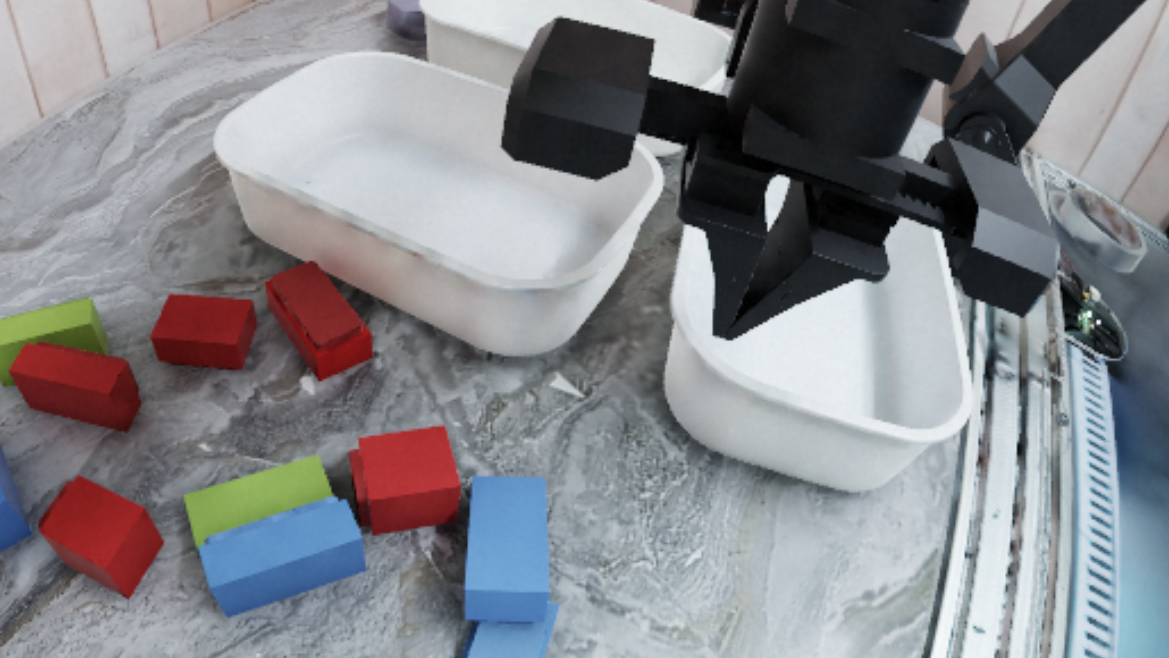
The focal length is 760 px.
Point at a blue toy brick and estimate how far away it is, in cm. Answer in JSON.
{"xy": [312, 550], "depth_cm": 28.5}
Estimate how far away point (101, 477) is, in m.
0.330
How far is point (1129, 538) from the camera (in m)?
0.347
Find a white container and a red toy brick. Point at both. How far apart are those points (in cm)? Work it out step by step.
White container: pixel (366, 196), depth ≈ 47.3 cm
Red toy brick: pixel (396, 495), depth ≈ 30.4 cm
Gap across the image ≈ 17.1 cm
Depth gap = 47.3 - 30.4 = 16.9 cm
Straight-line distance = sqrt(gap across the image^2 + depth gap^2) = sqrt(17.1^2 + 16.9^2) = 24.0 cm
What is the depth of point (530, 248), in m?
0.452
